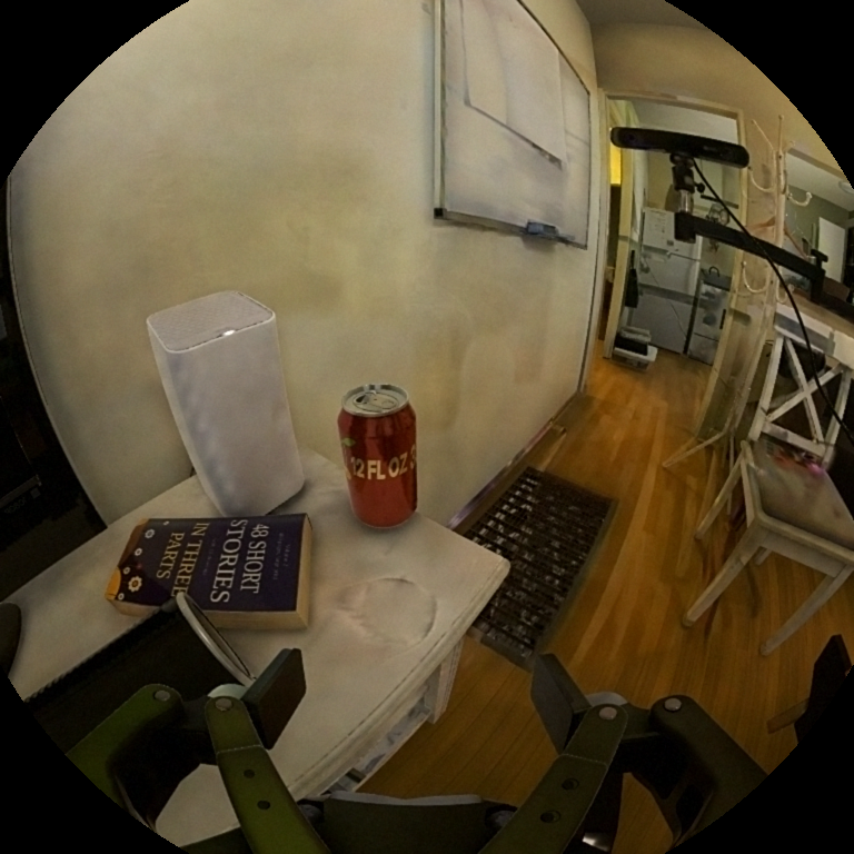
Question: which direction should the robot hand go, and how much, to face the white router tower straight on
I need it in cm. Roughly is fine.
Answer: Left by 15 centimetres, then up by 13 centimetres

Question: Project the fingertip-to-red soda can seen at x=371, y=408 vector onto the approach axis: how long is it, in cm? Roughly is fine.
Answer: About 13 centimetres

Question: Looking at this frame, should the TCP go left to align with the purple paperback book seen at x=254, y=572?
Answer: Yep

Question: Is the gripper to the left of the red soda can in the image?
Answer: Nope

Question: How far is the purple paperback book in front of your fingers, counting only the gripper's forward direction, in cm? Roughly is fine.
Answer: About 11 centimetres

